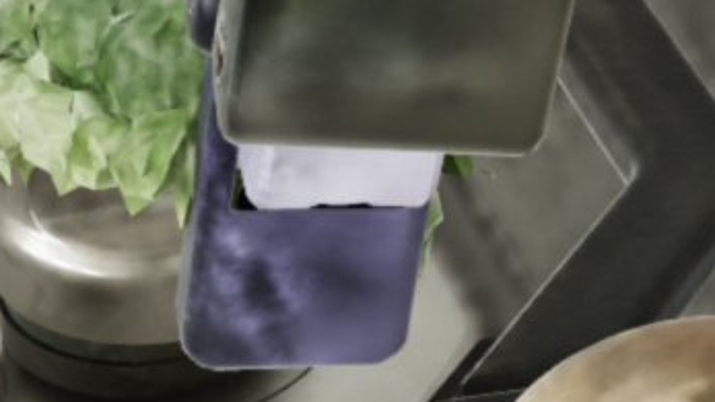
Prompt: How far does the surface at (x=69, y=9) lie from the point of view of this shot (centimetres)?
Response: roughly 42.6 cm

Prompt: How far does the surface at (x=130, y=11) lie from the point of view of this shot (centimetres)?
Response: roughly 42.3 cm

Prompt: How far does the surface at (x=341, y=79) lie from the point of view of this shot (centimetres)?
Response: roughly 36.8 cm

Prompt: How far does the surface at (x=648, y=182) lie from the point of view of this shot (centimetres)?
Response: roughly 61.0 cm

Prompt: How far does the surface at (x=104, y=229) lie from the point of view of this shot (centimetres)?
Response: roughly 60.9 cm

